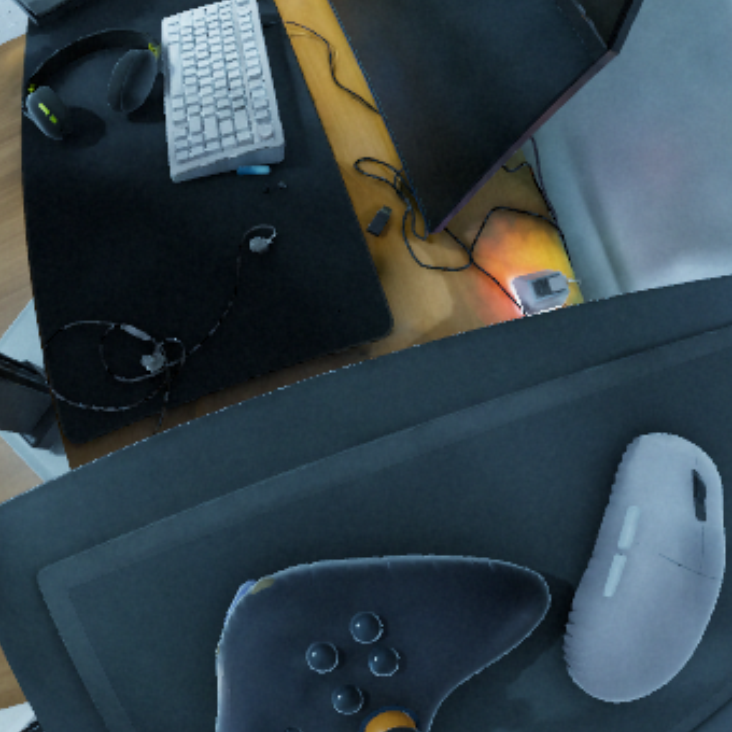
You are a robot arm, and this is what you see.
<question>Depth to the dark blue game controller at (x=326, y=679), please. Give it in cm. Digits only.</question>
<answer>11.5</answer>
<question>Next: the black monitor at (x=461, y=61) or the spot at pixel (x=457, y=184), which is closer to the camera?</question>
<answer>black monitor at (x=461, y=61)</answer>
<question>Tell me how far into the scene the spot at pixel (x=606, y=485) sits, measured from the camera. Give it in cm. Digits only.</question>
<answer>18.6</answer>
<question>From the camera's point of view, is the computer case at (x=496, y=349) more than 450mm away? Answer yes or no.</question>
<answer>no</answer>
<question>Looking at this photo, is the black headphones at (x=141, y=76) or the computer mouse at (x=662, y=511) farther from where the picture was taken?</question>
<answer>black headphones</answer>
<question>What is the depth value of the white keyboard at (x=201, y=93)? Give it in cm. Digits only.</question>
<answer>57.0</answer>
